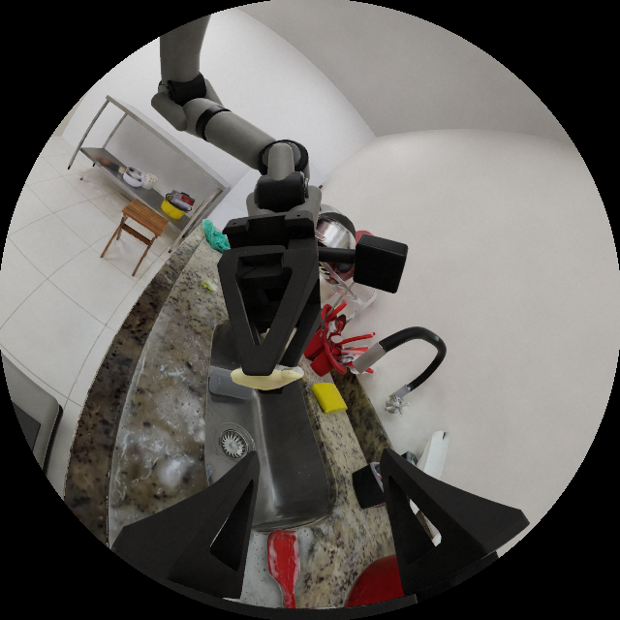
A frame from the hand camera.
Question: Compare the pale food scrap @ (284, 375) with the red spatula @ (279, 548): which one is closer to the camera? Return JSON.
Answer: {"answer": "pale food scrap"}

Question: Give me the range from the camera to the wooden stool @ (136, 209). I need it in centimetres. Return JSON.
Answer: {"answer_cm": 109.6}

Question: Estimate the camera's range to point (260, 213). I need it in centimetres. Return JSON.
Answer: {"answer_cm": 20.1}

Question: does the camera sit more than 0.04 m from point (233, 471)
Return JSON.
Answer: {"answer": true}

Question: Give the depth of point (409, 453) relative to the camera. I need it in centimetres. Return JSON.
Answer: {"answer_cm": 36.2}

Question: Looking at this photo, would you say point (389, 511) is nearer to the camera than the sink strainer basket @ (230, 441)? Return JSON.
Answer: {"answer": true}

